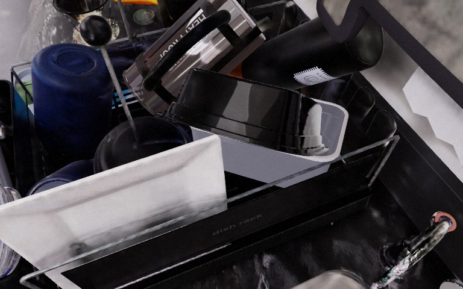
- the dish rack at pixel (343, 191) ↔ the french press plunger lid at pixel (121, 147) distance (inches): 10.5
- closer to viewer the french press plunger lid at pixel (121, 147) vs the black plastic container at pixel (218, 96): black plastic container
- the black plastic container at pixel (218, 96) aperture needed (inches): 2.1
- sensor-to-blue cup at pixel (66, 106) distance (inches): 15.6
